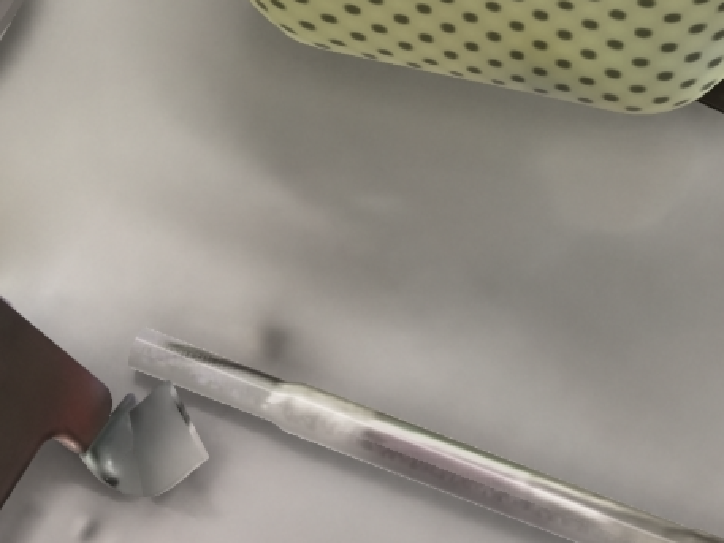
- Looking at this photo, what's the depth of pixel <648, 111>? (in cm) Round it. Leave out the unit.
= 62
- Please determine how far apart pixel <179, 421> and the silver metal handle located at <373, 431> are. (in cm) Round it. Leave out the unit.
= 3
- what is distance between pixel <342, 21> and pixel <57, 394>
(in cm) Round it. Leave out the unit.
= 9
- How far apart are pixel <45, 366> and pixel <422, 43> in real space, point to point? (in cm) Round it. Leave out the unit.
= 9
